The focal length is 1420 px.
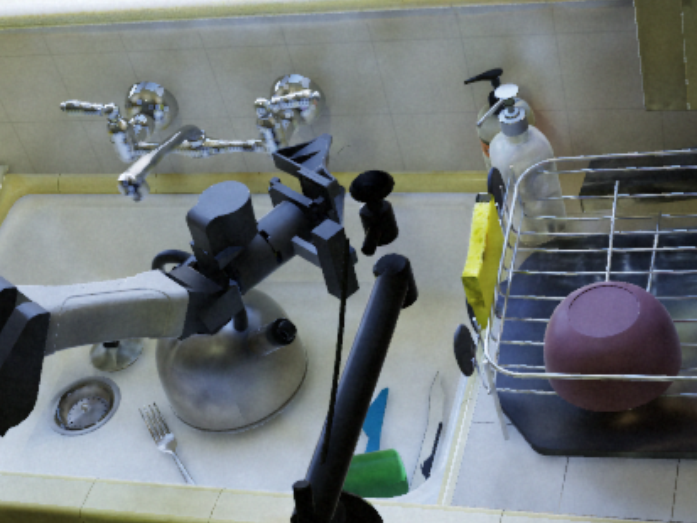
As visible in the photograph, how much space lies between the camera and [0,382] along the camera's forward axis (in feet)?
4.381

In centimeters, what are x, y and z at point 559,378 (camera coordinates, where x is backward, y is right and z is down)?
(-136.0, 20.1, 11.2)

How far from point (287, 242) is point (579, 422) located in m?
0.370

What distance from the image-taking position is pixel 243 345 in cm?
175.7

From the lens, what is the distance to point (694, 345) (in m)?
1.430

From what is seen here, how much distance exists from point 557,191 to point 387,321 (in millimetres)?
701

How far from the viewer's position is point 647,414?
4.760 ft

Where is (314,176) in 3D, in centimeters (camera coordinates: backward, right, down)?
(-155.1, -3.7, -9.3)

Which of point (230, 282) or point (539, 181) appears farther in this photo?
point (539, 181)

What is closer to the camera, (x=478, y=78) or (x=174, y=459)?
(x=478, y=78)

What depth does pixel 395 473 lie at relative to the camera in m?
1.628

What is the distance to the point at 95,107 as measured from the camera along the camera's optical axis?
5.743ft

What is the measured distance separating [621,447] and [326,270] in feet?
1.193

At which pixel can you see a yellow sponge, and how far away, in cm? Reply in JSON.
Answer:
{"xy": [476, 275], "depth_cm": 140.8}

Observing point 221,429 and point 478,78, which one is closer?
point 478,78

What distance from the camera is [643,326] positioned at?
136.9 centimetres

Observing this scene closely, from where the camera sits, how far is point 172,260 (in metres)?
1.731

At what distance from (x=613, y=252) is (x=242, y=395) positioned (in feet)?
1.605
